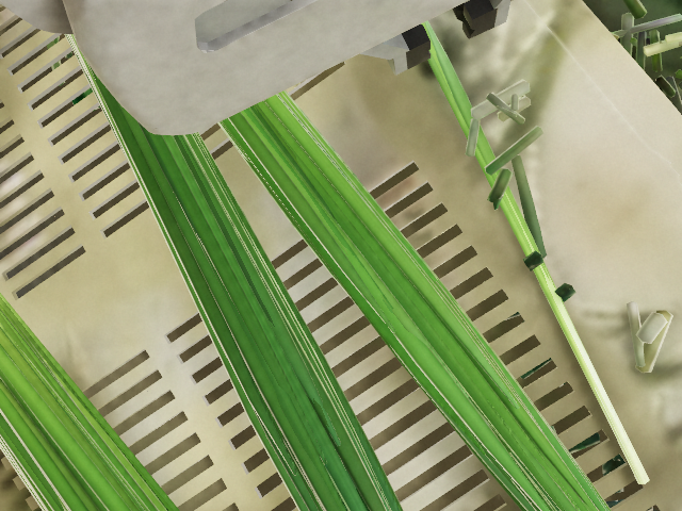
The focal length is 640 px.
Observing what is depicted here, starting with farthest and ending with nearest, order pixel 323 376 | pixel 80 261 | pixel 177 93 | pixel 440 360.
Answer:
pixel 80 261
pixel 323 376
pixel 440 360
pixel 177 93

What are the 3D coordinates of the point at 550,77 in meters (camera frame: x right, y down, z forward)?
(0.087, -0.074, 0.265)

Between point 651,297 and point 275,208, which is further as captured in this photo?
point 275,208

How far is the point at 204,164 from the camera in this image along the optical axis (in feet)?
0.86

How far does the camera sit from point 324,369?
25.0 centimetres

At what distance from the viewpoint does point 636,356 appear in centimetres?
24.4

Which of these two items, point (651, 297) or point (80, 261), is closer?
point (651, 297)

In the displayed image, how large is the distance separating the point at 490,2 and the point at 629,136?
84 mm

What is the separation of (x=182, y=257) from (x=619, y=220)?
0.17m

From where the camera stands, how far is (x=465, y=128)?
0.27 metres

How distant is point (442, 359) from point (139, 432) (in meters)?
0.14

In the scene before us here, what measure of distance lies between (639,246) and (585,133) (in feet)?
0.16

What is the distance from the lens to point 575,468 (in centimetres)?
22.6

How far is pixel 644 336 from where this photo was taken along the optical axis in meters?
0.24

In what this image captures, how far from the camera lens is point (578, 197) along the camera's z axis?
10.10 inches

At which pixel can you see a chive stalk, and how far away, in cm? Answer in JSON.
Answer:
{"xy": [563, 315], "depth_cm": 24.9}

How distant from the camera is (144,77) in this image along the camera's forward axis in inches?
6.17

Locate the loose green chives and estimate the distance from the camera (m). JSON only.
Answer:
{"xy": [502, 186], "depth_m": 0.258}

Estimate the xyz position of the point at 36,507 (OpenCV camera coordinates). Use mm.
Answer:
(-134, 111, 282)
